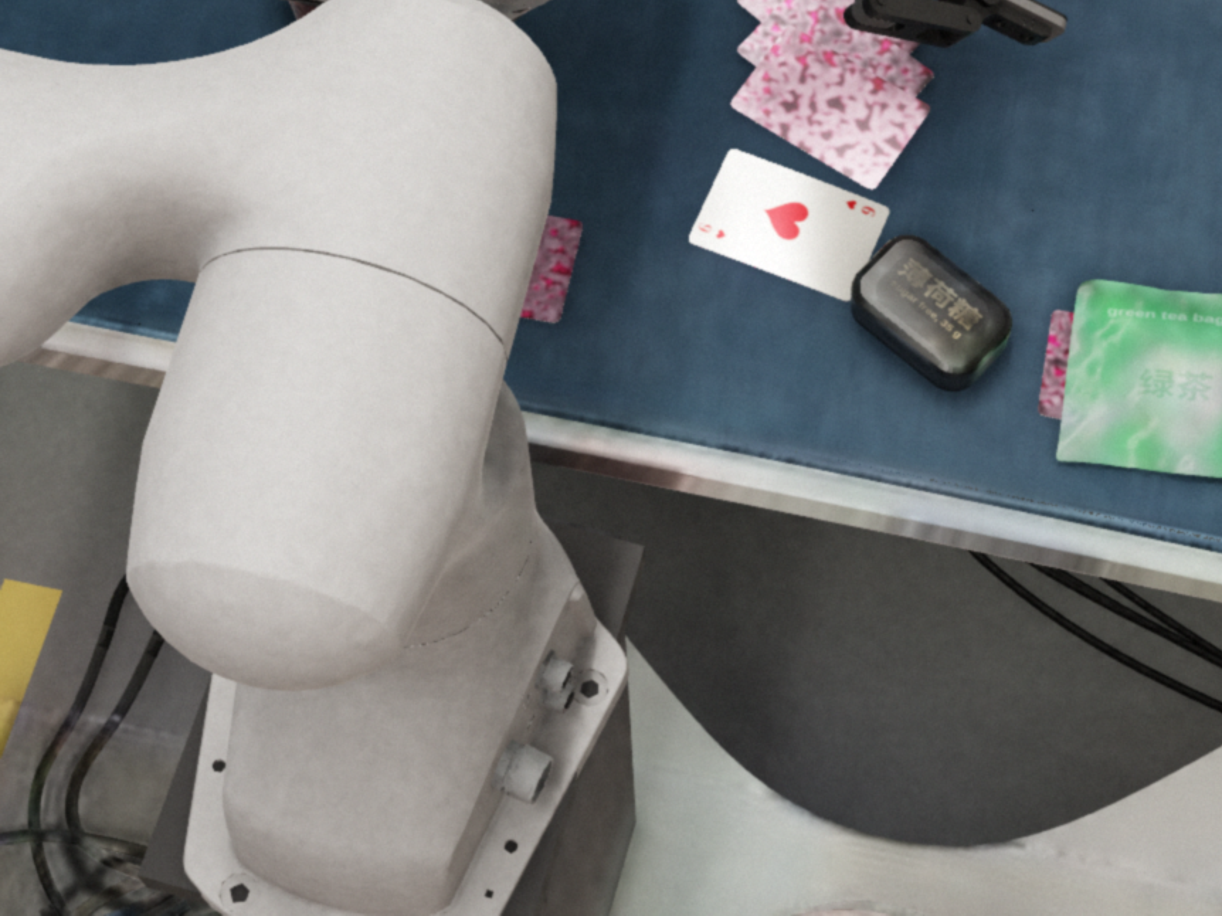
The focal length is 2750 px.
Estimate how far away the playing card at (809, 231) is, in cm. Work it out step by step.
True size ≈ 8.6 cm
Edge pixels: (709, 194), (871, 255)
Size in pixels = √((871 − 709)² + (255 − 194)²) = 173 px
Distance = focal length × true size / size in pixels = 2750 × 8.6 / 173 = 136.7 cm
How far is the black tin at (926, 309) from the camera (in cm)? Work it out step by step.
True size ≈ 7.7 cm
Edge pixels: (867, 261), (992, 362)
Size in pixels = √((992 − 867)² + (362 − 261)²) = 161 px
Distance = focal length × true size / size in pixels = 2750 × 7.7 / 161 = 131.5 cm
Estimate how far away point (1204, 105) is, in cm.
139.3
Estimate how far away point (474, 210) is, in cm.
92.7
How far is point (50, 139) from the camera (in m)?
0.894
